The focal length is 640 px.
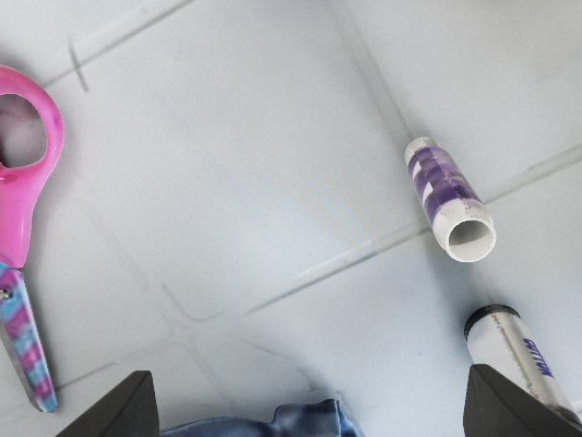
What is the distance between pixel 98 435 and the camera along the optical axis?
0.083m

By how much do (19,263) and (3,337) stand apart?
3.2 centimetres

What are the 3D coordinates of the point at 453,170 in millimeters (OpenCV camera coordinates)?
(41, -12, 158)

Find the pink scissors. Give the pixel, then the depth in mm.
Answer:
[9, 313], 208 mm

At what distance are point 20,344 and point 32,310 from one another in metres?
0.015

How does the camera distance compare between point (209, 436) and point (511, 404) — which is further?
point (209, 436)

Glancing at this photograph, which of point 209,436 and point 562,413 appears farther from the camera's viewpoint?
point 209,436

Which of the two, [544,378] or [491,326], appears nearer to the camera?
[544,378]

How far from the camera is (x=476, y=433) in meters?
0.106

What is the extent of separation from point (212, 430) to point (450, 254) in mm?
119

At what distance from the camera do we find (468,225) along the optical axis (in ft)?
0.494

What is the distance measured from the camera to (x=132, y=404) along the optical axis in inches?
3.81

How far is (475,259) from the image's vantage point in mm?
139

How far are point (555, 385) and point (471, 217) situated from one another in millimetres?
68

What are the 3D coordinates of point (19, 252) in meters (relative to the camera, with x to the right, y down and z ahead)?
(-0.083, 0.011, 0.196)

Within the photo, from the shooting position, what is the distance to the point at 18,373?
220 millimetres

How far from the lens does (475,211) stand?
13.7 centimetres

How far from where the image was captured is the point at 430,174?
0.159 meters

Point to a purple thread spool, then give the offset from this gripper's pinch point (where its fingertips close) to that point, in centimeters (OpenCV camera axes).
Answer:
(449, 185), offset (3.4, -3.9, 3.7)
